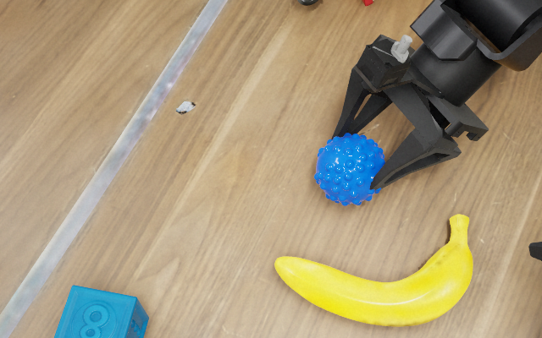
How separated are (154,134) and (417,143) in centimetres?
26.5

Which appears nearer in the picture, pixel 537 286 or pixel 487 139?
pixel 537 286

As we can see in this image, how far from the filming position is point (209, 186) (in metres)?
0.661

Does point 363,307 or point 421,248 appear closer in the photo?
point 363,307

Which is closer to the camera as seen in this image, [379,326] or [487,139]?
[379,326]

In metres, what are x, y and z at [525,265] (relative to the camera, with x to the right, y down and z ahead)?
(0.218, 0.083, 0.615)

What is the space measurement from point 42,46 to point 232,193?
0.266m

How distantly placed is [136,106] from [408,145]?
285mm

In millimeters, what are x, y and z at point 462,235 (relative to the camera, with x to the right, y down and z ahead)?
(162, 56, 606)

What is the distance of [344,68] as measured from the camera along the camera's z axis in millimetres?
719

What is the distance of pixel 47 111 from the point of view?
0.705m

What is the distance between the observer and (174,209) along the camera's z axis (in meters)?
0.650

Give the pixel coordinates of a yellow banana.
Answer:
(439, 274)

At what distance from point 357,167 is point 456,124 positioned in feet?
0.298

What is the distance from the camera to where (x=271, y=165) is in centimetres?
66.9

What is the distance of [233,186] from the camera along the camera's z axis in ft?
2.165

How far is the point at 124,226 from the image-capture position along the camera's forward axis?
644 millimetres

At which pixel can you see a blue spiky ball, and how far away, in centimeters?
[360,160], 58.7 centimeters

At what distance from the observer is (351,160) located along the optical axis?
0.586m
